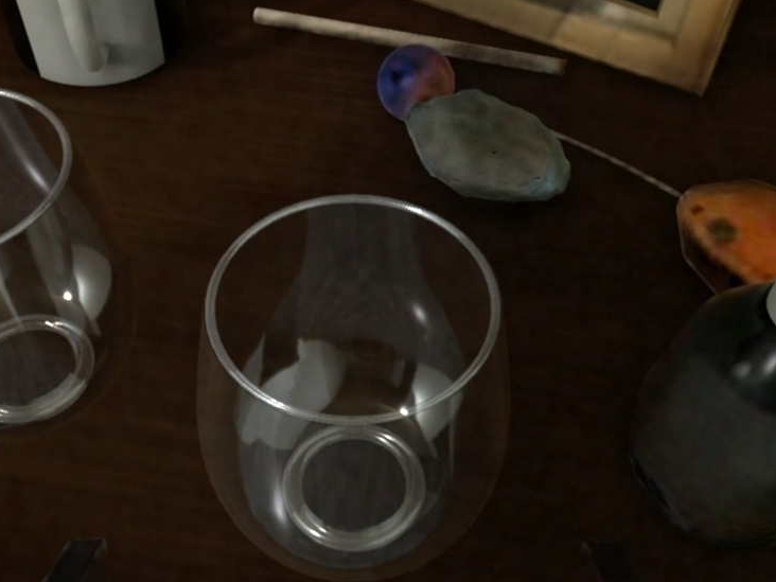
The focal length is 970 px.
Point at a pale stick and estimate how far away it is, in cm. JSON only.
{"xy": [366, 34], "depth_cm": 43.8}
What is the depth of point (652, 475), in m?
0.286
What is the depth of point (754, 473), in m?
0.257
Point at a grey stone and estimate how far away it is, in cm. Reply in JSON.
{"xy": [495, 130], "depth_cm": 33.7}
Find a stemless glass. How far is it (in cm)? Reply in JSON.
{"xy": [301, 411], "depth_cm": 20.6}
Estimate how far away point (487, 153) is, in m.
0.334
